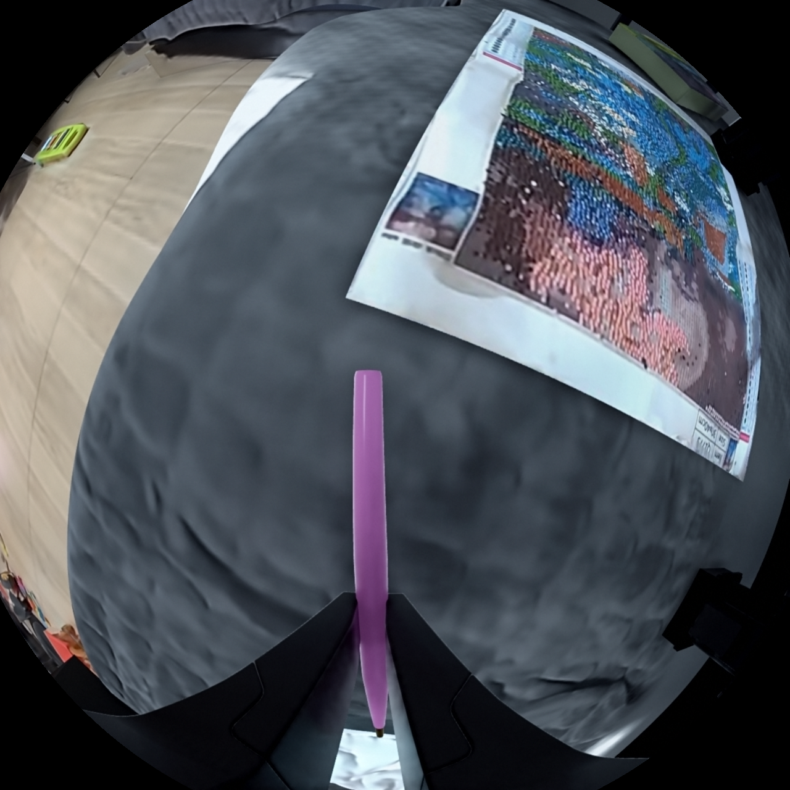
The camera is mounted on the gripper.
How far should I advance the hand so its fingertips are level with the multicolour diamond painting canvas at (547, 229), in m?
Roughly 0.045 m ahead of the tips.
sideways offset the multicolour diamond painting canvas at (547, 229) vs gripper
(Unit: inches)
Looks like 2.9 in right.
